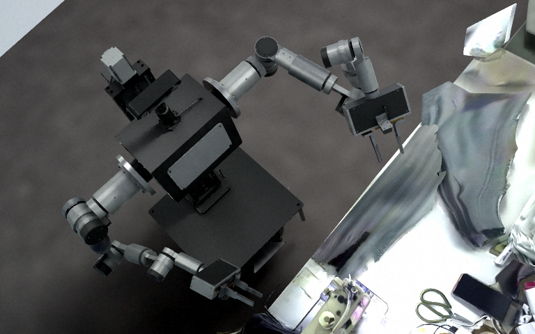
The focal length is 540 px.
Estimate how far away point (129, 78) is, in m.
1.543
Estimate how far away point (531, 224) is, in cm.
156.5
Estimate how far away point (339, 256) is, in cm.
173.7
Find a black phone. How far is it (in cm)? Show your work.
Pixel: (487, 304)
Endpoints: (476, 308), (489, 286)
Apparent size = √((489 - 476)² + (308 - 286)²) = 26 px
Physical size ≈ 7.8 cm
Depth = focal length · physical size / apparent size = 540 · 7.8 / 26 = 162.0 cm
